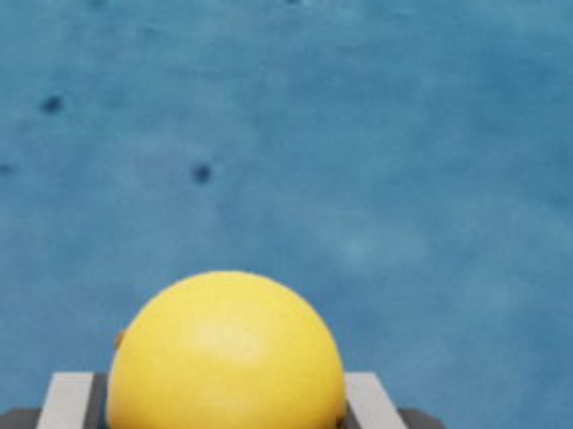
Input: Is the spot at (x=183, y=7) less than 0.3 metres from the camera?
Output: No
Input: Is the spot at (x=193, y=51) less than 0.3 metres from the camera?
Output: No
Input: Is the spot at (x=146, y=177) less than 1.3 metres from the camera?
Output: Yes
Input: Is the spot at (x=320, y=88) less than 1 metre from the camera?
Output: Yes
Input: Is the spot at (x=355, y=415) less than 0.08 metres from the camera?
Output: No
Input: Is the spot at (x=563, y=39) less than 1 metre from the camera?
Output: Yes
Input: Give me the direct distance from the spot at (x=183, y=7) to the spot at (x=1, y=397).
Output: 0.181 metres
